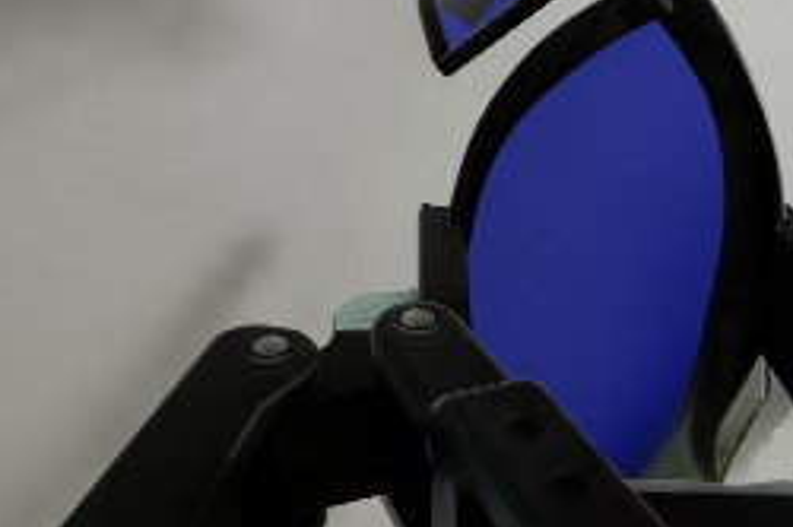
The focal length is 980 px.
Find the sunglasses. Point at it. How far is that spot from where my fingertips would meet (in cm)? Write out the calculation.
Where the fingertips would meet: at (595, 247), depth ≈ 17.2 cm
Sunglasses: at (623, 204), depth ≈ 15.3 cm
Ahead = object depth - fingertip depth = 15.3 - 17.2 = -1.9 cm
Right of the fingertips ≈ 0.0 cm
Down from the fingertips ≈ -0.8 cm
Distance = √(ahead² + right² + down²) = √((-1.9)² + 0.0² + (-0.8)²) = 2.1 cm
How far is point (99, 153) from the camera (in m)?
0.180
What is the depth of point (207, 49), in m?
0.189
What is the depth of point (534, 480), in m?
0.088
